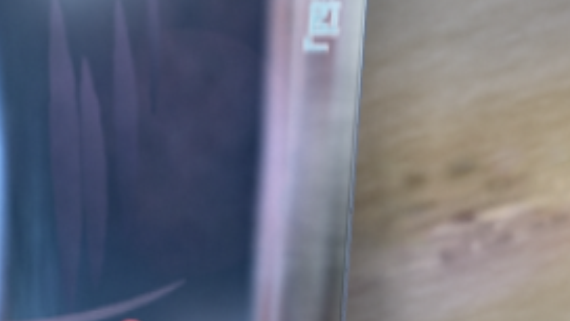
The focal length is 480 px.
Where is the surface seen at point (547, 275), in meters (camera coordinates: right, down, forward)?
(0.062, 0.030, 0.145)

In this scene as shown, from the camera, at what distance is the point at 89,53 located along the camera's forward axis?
7.9cm

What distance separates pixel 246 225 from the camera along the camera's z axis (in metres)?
0.09

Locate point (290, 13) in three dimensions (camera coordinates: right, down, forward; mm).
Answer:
(-1, -25, 87)

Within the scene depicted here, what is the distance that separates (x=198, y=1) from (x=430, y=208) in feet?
0.27

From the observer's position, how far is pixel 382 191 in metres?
0.13

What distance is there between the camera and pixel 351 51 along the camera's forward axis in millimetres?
91

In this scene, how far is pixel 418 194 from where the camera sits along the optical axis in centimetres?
13.3

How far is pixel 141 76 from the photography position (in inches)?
3.22

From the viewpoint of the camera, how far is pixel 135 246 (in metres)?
0.08

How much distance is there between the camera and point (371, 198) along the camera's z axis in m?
0.13

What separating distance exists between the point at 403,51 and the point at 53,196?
0.09 m

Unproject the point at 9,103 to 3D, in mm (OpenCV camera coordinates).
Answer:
(-49, -10, 76)

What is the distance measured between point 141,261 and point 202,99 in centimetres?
3.2

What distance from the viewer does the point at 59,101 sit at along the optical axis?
0.257 feet
